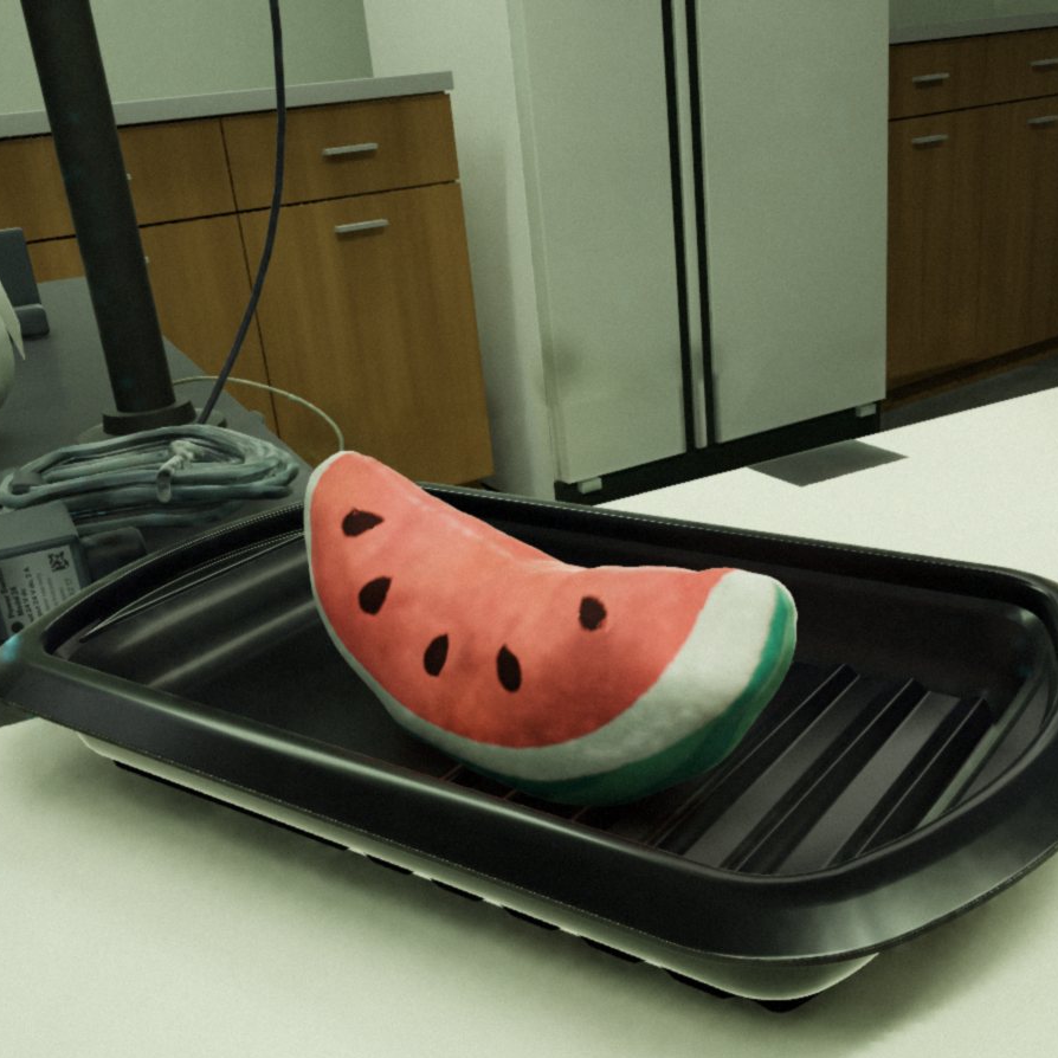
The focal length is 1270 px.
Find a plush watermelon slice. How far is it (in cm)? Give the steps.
Position in the image: (502, 677)
Edge pixels: (488, 777), (553, 558)
Apparent size = √((553 - 488)² + (777 - 558)²) = 228 px
Physical size ≈ 4.7 cm
Distance from the camera = focal length · physical size / apparent size = 1270 · 4.7 / 228 = 26.2 cm
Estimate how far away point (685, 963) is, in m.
0.208
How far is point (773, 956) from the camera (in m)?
0.179
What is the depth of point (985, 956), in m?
0.216
